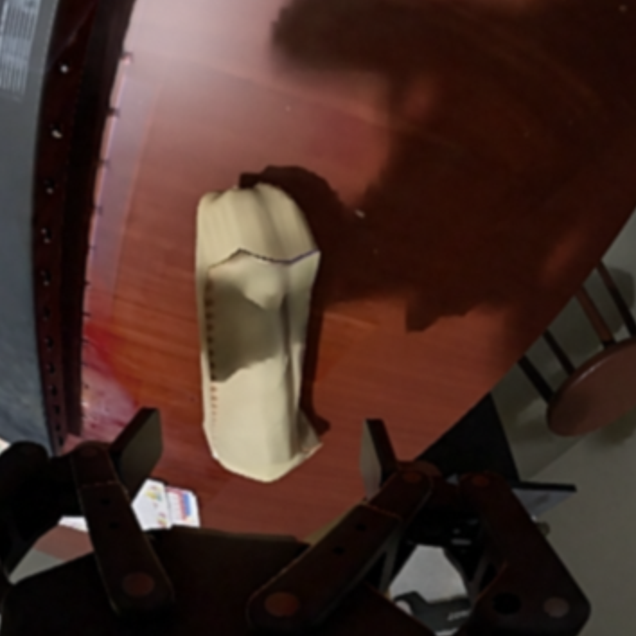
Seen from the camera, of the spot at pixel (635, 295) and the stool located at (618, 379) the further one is the spot at pixel (635, 295).
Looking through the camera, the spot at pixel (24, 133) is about 0.111 metres away.
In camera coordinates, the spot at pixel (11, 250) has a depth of 0.145 metres.
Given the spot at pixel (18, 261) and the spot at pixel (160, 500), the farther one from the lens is the spot at pixel (160, 500).
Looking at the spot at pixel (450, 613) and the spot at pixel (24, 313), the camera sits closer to the spot at pixel (24, 313).
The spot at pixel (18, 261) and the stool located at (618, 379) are 1.009 metres apart.
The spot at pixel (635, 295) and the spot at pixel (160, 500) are 1.560 metres apart.
